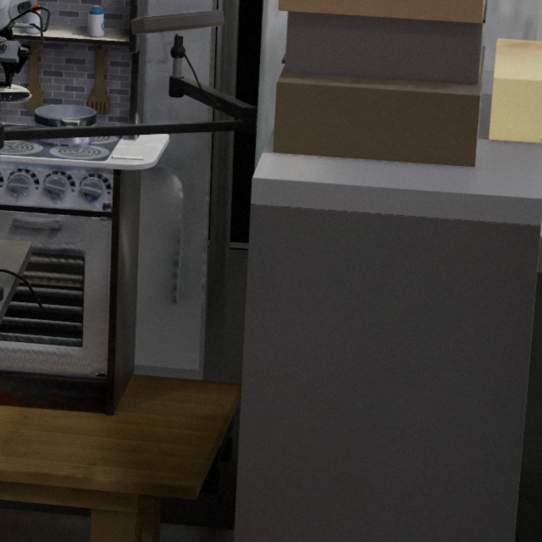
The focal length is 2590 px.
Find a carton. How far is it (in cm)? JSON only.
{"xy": [435, 117], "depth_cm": 420.0}
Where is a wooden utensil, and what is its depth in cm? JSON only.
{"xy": [99, 99], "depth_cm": 523.0}
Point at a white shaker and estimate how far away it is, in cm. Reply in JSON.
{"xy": [98, 25], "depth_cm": 508.4}
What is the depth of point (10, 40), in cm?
500.4
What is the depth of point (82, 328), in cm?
510.4
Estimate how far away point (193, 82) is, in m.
4.613
